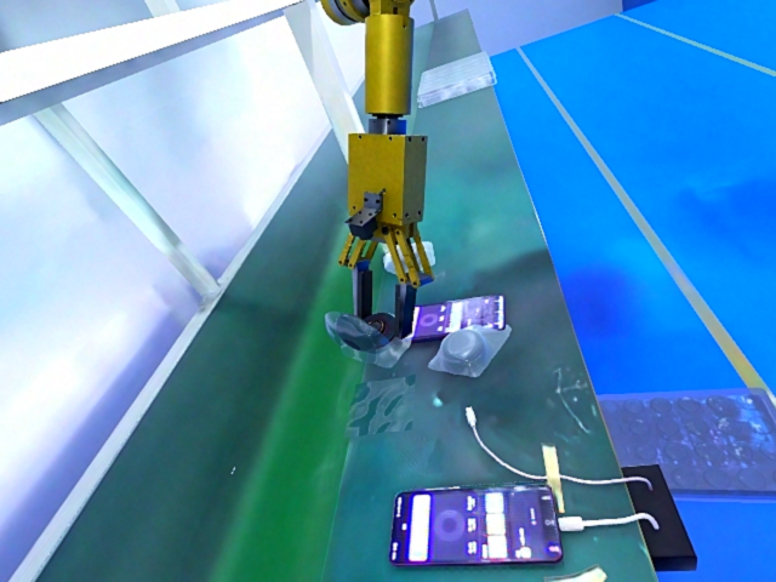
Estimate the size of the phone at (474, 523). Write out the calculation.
Physical size ≈ 17.5 cm
Edge pixels: (391, 526), (581, 521)
Size in the image = sqrt((581 - 391)^2 + (526 - 521)^2) = 190 px
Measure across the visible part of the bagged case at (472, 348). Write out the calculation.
Physical size ≈ 6.2 cm
Edge pixels: (451, 333), (489, 361)
Size in the image = sqrt((489 - 451)^2 + (361 - 333)^2) = 47 px
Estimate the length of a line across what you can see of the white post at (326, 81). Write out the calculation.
Physical size ≈ 5.1 cm
Edge pixels: (315, 86), (343, 74)
Size in the image = sqrt((343 - 315)^2 + (86 - 74)^2) = 30 px
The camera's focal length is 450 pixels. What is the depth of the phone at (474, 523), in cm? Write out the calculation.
Depth = focal length * physical size / size in the image = 450 * 17.5 / 190 = 41.4 cm
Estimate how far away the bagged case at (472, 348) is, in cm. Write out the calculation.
Depth = focal length * physical size / size in the image = 450 * 6.2 / 47 = 59.4 cm
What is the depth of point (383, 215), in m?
0.503
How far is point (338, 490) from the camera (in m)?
0.506
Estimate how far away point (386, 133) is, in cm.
47.8
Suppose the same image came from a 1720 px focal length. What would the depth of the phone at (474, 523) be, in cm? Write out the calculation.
Depth = focal length * physical size / size in the image = 1720 * 17.5 / 190 = 158.4 cm
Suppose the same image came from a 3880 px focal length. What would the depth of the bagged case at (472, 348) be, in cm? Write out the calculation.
Depth = focal length * physical size / size in the image = 3880 * 6.2 / 47 = 511.8 cm
